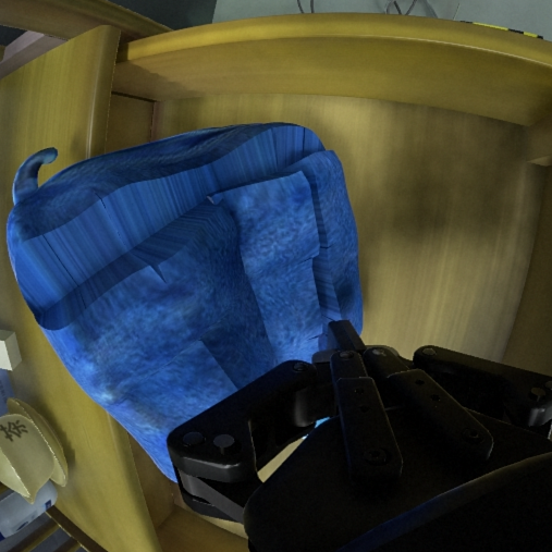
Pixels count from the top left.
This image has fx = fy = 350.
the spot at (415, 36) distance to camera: 101 millimetres.
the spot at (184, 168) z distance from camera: 152 millimetres.
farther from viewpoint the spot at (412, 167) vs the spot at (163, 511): The spot at (163, 511).
